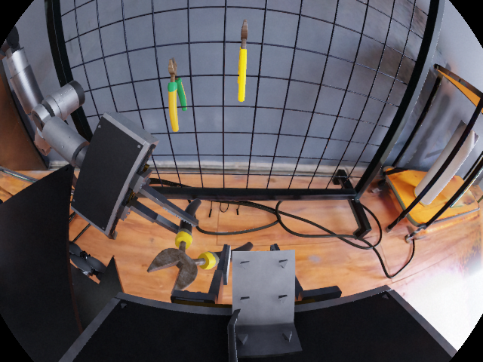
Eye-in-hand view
**Robot, how far forward along the gripper's pointing direction is the black cable seen at (x=239, y=231) from your fingertips? Answer in cm. Leave out the unit.**
38.1

**how much do i slide the jaws over and up or down so they're lined up on the yellow handled cutters seen at (x=241, y=78)
Answer in cm.**
left by 0.9 and up by 23.6

**Determine the lateral and vertical displacement of the end effector required to align it with the black handled pliers seen at (x=210, y=259) in the tool frame. Answer in cm.**
left by 4.8 and down by 2.7

**In which lateral direction, left or right, does the black cable seen at (x=239, y=231) sit relative to the gripper?**
left

**What's the camera's distance to the point at (x=89, y=173)? Answer in cm. Leave out the unit.**
19.6

**What's the horizontal offset of the point at (x=89, y=173) from the tool tip in this view? Answer in cm.**
left by 21.2

